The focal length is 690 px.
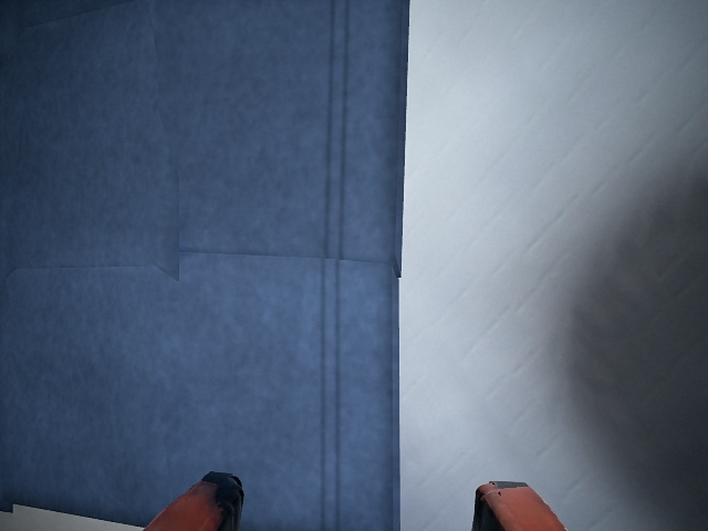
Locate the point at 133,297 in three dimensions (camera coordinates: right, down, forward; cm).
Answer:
(-6.1, 0.9, 18.9)

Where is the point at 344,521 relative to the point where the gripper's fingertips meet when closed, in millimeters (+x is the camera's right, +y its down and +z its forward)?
(-3, 18, 46)

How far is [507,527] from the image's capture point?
99 millimetres

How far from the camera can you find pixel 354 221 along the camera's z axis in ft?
0.549

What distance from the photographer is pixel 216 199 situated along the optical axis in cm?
18.0

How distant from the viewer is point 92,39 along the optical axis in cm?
19.9

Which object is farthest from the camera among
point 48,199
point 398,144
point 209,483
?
point 48,199

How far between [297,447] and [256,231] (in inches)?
2.17

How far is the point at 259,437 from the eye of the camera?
0.569 feet

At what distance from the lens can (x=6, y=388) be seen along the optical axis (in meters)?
0.215

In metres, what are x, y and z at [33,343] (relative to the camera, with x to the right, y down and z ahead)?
(-0.098, 0.024, 0.209)

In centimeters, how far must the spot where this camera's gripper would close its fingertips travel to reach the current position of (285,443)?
5.5

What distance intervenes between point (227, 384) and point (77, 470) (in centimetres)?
5.7

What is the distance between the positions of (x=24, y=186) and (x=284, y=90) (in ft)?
0.319

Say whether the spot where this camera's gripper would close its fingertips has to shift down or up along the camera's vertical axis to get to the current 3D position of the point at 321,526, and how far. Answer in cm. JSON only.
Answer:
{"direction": "down", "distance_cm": 1.9}

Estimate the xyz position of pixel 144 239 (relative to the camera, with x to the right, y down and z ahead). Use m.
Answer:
(-0.057, -0.007, 0.187)

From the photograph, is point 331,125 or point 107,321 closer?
point 331,125

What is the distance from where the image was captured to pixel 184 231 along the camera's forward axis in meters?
0.183

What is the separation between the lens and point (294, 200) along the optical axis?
17.2cm

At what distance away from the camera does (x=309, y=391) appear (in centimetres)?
17.0

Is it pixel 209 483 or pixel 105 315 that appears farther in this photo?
pixel 105 315

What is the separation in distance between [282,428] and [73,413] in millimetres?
69

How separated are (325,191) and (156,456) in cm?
8.3

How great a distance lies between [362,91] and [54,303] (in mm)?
113

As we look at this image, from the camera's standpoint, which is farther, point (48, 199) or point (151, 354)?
point (48, 199)

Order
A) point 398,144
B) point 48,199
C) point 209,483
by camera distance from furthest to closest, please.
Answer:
point 48,199 > point 398,144 > point 209,483
